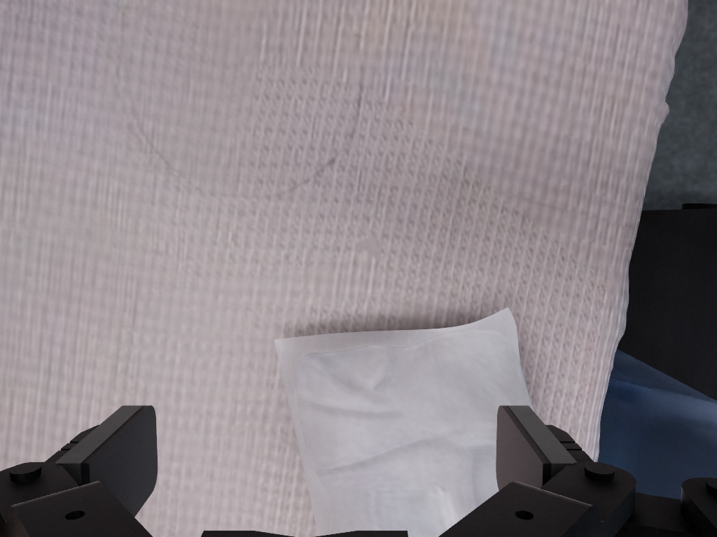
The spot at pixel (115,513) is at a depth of 8 centimeters.
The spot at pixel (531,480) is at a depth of 12 centimeters.
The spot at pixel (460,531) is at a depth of 8 centimeters.
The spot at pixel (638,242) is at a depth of 59 centimeters.
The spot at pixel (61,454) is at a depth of 13 centimeters.
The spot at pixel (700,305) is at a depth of 47 centimeters.
